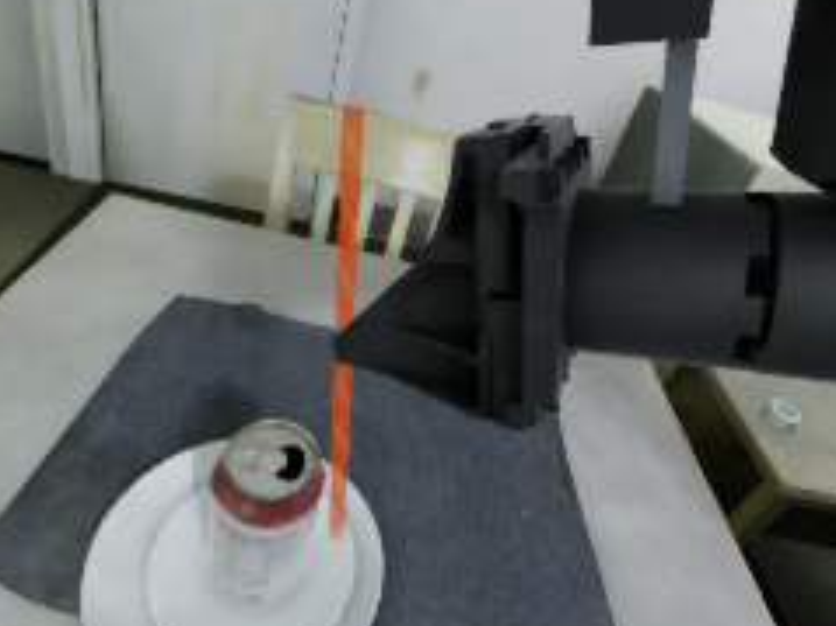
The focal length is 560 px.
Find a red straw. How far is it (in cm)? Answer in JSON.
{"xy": [351, 243], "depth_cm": 22.9}
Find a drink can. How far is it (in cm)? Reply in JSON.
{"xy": [278, 529], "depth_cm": 31.9}
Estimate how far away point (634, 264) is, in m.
0.165
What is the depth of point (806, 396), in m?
1.453
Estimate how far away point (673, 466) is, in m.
0.604
